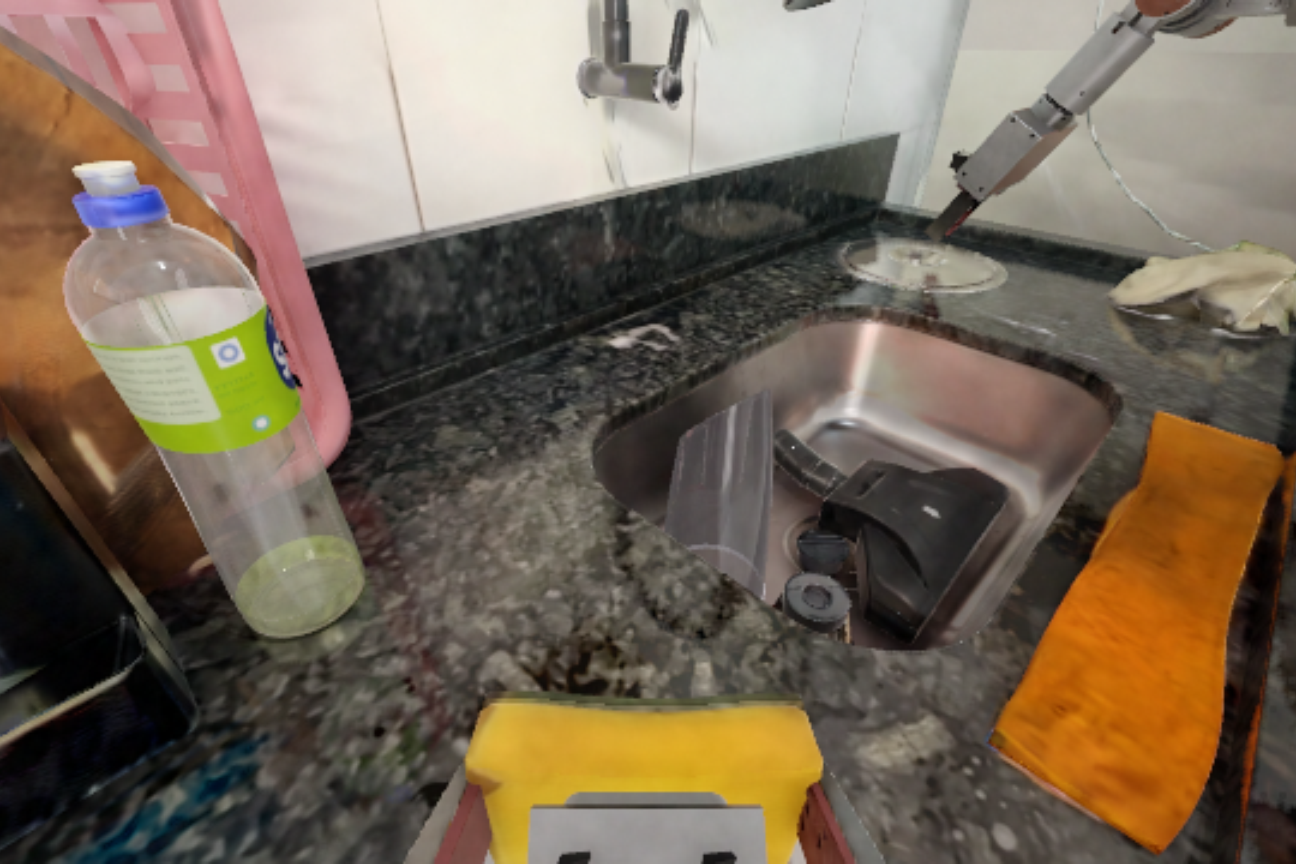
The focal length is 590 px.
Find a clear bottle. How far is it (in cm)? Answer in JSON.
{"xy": [133, 313], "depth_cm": 21.3}
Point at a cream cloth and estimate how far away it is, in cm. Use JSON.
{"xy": [1225, 298], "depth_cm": 64.1}
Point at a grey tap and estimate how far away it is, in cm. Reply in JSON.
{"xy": [610, 78], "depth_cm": 52.5}
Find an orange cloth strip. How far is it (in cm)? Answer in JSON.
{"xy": [1126, 728], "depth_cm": 27.7}
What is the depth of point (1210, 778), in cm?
26.3
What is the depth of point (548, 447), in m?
0.469
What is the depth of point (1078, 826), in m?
0.247
